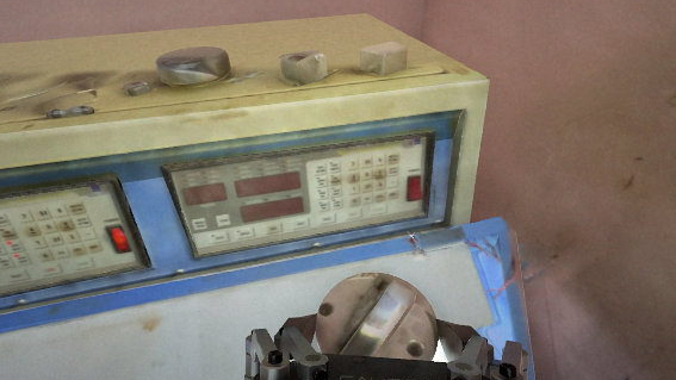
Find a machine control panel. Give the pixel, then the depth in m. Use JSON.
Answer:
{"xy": [290, 198], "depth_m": 0.328}

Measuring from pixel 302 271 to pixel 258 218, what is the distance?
0.082 meters

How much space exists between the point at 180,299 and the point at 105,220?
0.367ft

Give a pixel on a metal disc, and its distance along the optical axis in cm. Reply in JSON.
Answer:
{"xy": [205, 66], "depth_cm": 31.5}

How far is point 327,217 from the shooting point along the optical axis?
34.4cm

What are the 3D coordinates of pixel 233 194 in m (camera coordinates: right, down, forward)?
(-0.102, 0.005, 0.314)

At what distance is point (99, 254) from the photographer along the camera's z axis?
0.306m

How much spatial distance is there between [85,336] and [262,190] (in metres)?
0.180

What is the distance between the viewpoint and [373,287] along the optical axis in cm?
23.0

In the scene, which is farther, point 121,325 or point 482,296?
point 482,296

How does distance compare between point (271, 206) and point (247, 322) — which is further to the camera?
point (271, 206)

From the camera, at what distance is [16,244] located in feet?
0.943

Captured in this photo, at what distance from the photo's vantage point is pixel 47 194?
0.279 m

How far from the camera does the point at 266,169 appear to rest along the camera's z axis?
0.312m

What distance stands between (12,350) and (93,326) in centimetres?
5.6

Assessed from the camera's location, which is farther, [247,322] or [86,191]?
[86,191]

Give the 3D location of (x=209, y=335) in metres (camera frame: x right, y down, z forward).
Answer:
(-0.101, 0.114, 0.250)

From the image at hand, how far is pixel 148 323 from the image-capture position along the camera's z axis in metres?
0.251

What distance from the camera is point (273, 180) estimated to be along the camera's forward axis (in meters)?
0.318

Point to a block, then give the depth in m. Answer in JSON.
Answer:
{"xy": [378, 58], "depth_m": 0.324}
